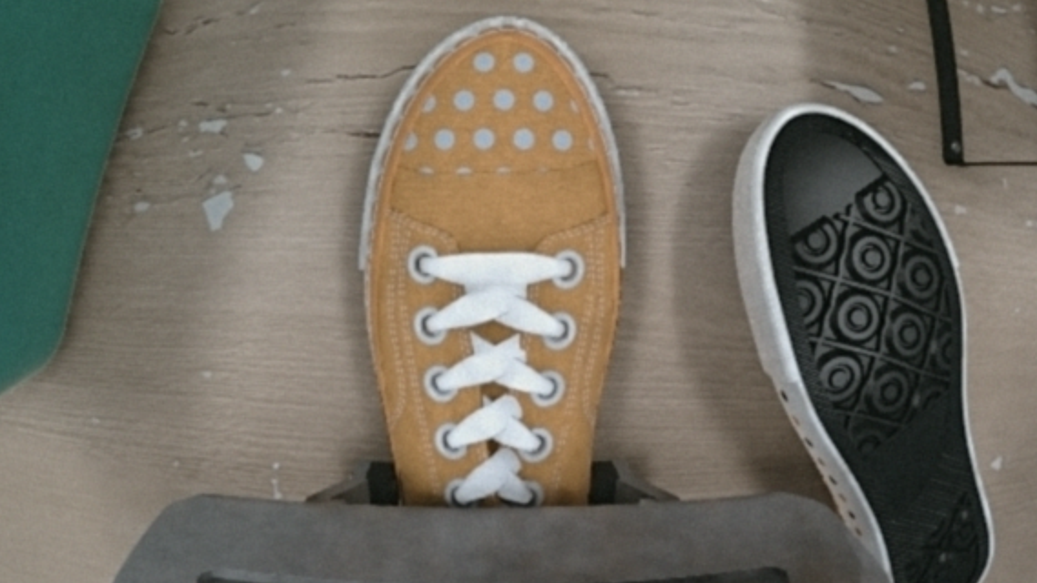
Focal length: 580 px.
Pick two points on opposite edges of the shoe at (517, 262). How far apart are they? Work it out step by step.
Physical size ~ 8.3 cm
Edges: (359, 262), (624, 262)
Apparent size = 624 - 359 = 265 px
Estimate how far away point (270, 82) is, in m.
0.202
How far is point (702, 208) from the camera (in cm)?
21.0
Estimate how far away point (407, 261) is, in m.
0.169
